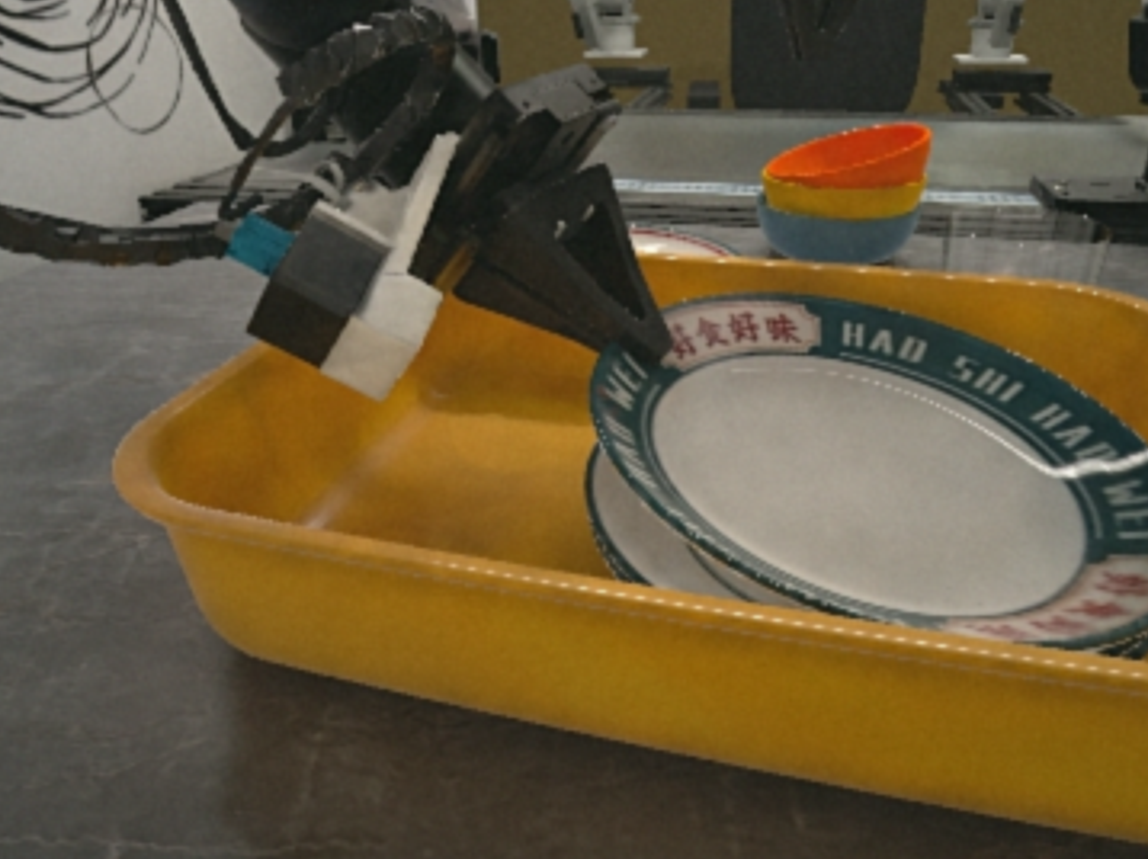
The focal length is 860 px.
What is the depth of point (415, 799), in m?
0.232
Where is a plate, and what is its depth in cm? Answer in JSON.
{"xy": [861, 463], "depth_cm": 30.5}
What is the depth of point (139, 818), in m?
0.228
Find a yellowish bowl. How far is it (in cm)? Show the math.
Position in the image: (851, 206)
Endpoints: (766, 193), (919, 196)
Size in pixels = √((919 − 766)² + (196 − 193)²) = 153 px
Real size ≈ 10.1 cm
Distance = focal length × real size ÷ size in pixels = 860 × 10.1 ÷ 153 = 56.8 cm
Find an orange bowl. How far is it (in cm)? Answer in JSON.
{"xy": [893, 161], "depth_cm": 55.4}
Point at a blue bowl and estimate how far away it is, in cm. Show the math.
Position in the image: (822, 245)
Endpoints: (760, 224), (910, 236)
Size in pixels = √((910 − 760)² + (236 − 224)²) = 150 px
Real size ≈ 10.2 cm
Distance = focal length × real size ÷ size in pixels = 860 × 10.2 ÷ 150 = 58.5 cm
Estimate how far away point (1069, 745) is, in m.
0.192
